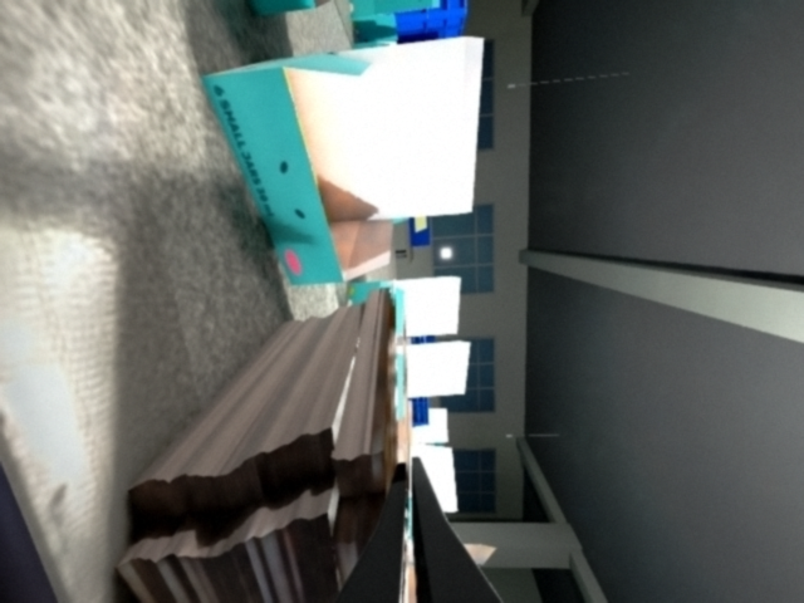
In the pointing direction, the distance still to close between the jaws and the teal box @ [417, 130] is 33 cm.
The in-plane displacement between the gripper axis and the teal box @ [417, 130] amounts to 2 cm right and 16 cm up.
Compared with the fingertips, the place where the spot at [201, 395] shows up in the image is higher.
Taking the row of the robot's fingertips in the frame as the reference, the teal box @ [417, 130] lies above it.
